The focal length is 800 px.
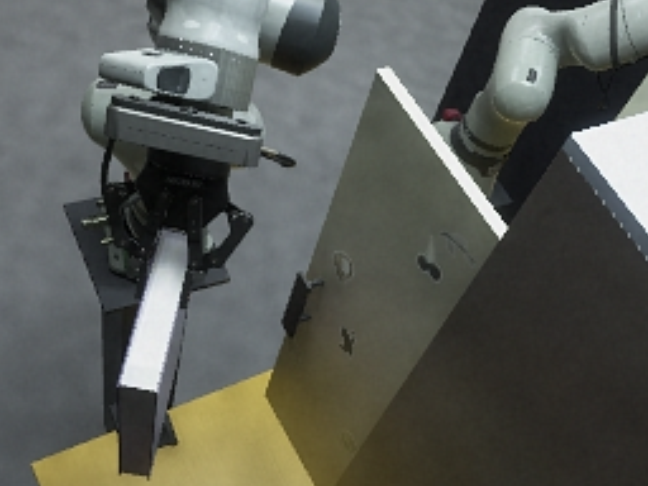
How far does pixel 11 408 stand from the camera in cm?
219.1

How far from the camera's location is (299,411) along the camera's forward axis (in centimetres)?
128.6

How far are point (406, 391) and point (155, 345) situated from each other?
31.1cm

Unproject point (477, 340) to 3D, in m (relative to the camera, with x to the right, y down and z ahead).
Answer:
(0.147, 0.094, 0.745)

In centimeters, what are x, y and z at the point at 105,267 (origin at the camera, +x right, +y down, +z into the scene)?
(-37.9, 4.7, 141.5)

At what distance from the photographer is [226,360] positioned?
2410mm

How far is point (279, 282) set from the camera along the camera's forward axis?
103.05 inches

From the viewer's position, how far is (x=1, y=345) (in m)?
2.29

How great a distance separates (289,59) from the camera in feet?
2.61

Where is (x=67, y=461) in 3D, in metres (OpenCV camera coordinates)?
(-0.450, 0.390, 1.407)

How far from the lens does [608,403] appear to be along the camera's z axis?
1.990 feet

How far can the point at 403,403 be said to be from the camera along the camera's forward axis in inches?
35.88

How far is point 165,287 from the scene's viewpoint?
757 mm
